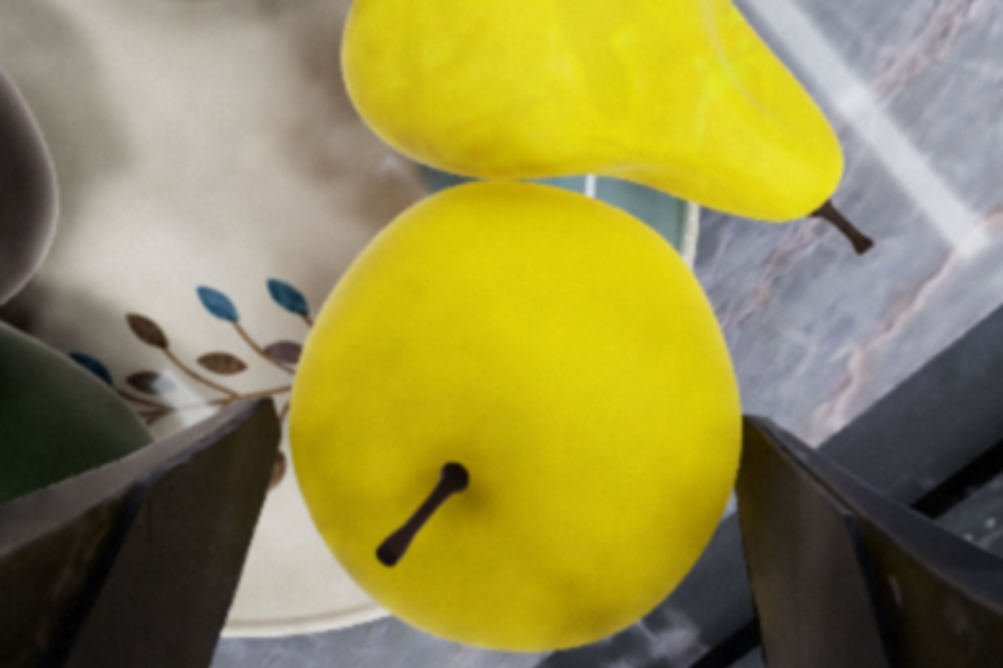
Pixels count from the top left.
* **breadth of the yellow round fruit (centimetres):** 6.8
* **estimated depth of the yellow round fruit (centimetres):** 11.3
